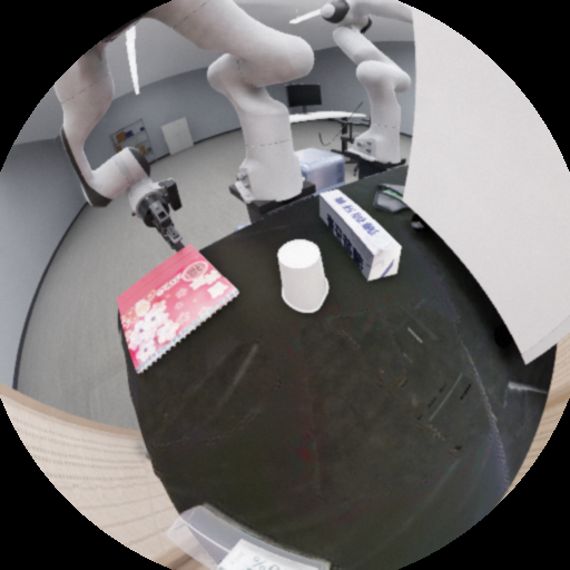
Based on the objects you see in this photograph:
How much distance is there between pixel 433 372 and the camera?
0.209 meters

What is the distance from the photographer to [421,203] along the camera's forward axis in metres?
0.324

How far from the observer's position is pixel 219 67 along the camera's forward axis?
10.06 inches

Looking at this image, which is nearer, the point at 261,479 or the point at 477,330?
the point at 261,479

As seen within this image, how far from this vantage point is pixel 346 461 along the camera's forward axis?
0.165 m

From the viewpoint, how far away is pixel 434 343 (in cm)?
23.3

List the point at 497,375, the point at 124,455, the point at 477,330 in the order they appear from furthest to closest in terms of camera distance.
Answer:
the point at 124,455 > the point at 477,330 > the point at 497,375

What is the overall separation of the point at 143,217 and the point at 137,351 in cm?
31.5

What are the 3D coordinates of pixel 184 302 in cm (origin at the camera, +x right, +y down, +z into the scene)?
(-16.8, 2.9, 32.3)

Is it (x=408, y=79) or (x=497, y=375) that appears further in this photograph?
(x=408, y=79)

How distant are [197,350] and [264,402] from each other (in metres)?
0.123

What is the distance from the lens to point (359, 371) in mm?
232

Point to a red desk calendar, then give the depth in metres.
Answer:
[160, 296], 0.339 metres

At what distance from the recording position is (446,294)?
27.8 centimetres

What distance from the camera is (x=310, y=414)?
0.679ft

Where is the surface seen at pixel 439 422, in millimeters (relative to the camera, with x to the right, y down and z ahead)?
(185, 165, 167)

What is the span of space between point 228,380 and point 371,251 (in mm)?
260

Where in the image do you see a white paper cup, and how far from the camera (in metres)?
(307,293), 0.276 metres

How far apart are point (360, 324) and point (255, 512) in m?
0.275
